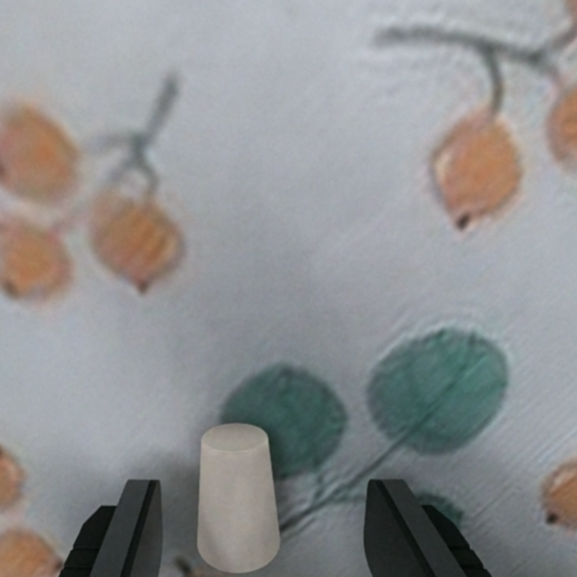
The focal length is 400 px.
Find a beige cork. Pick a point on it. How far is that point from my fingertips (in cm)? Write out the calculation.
Where the fingertips would meet: pixel (265, 526), depth ≈ 8.9 cm
Beige cork: pixel (237, 517), depth ≈ 8.8 cm
Forward = object depth - fingertip depth = 8.8 - 8.9 = -0.1 cm
Right of the fingertips ≈ -0.6 cm
Down from the fingertips ≈ -0.3 cm
Total distance = sqrt(forward^2 + right^2 + down^2) = sqrt((-0.1)^2 + (-0.6)^2 + (-0.3)^2) = 0.7 cm
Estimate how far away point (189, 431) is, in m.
0.104
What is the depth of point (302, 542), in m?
0.110
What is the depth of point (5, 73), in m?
0.086
